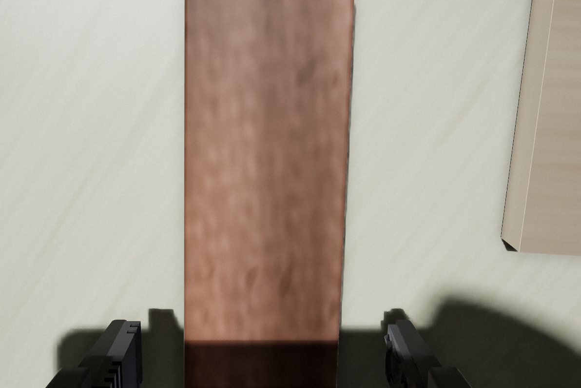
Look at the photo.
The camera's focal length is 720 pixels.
(1) How far must the arm move sideways so the gripper is aligned with the spot at pixel column 543, row 186?
(1) 7.5 cm to the right
(2) 7.5 cm to the left
Solution: 1
(2) What left-right shift would put the TCP in line with the spot at pixel column 569, row 171?
(1) 8.2 cm to the right
(2) 8.2 cm to the left
Solution: 1
(3) If I wanted my jaws lined up with the spot at pixel column 545, row 122, how far would I slide sideways?
(1) 7.4 cm to the left
(2) 7.4 cm to the right
Solution: 2
(4) How far forward is the spot at pixel column 543, row 186, measured from the fingertips along where the gripper points?
(1) 4.1 cm
(2) 6.6 cm
(3) 2.6 cm
(4) 1.6 cm
Solution: 4
(5) Give the along-axis distance from the fingertip plane to the spot at pixel column 569, row 171.
(1) 1.6 cm
(2) 3.0 cm
Solution: 1
(6) Tell me the distance from the viewpoint to the spot at pixel column 545, row 122.
(1) 18.9 cm
(2) 2.7 cm
(3) 5.2 cm
(4) 9.9 cm
Solution: 1
